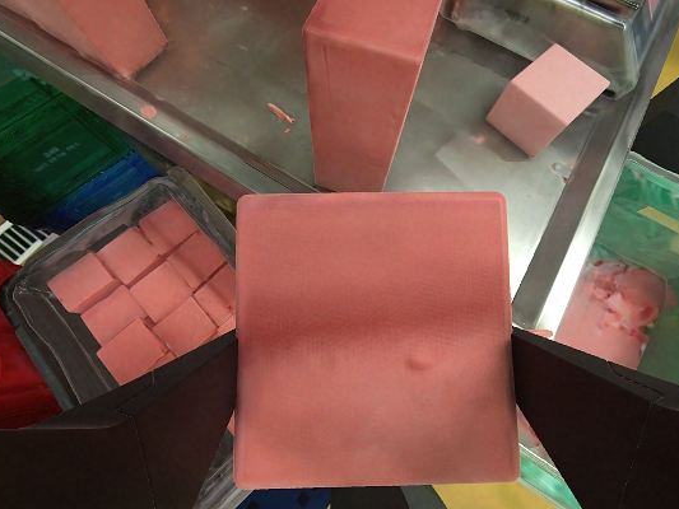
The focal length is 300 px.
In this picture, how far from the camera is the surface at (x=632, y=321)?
0.581 meters.
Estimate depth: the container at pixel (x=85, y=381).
0.506 meters.
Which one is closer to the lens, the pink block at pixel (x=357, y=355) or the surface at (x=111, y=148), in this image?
The pink block at pixel (x=357, y=355).
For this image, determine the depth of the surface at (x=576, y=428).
0.068 meters.
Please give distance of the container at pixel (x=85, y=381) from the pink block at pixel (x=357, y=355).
0.618 meters.
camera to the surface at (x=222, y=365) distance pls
0.082 meters.
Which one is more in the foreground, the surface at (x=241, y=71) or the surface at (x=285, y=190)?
The surface at (x=285, y=190).
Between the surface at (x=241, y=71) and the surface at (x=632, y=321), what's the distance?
0.860 meters.
